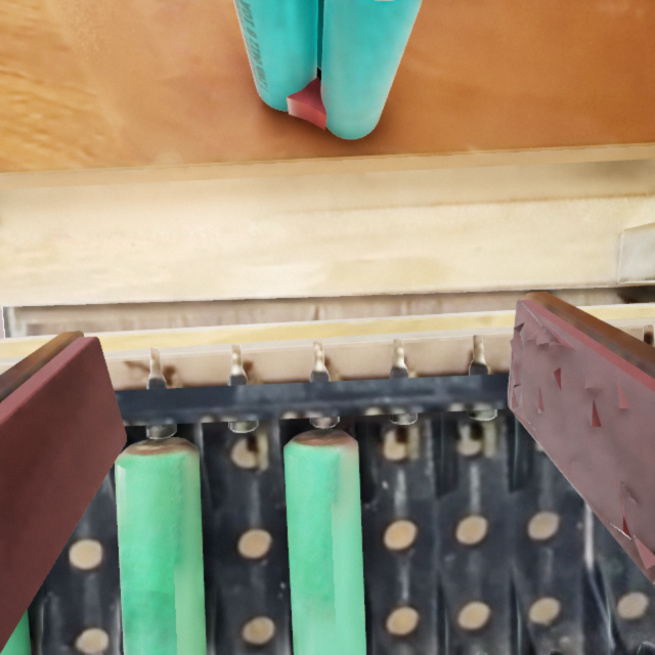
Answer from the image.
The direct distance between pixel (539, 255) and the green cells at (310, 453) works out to 12.7 cm.
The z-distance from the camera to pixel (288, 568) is 12.5 cm.
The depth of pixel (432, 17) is 13.6 cm.
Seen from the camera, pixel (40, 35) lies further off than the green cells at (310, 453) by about 2.5 cm.
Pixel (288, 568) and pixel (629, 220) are 17.9 cm apart.
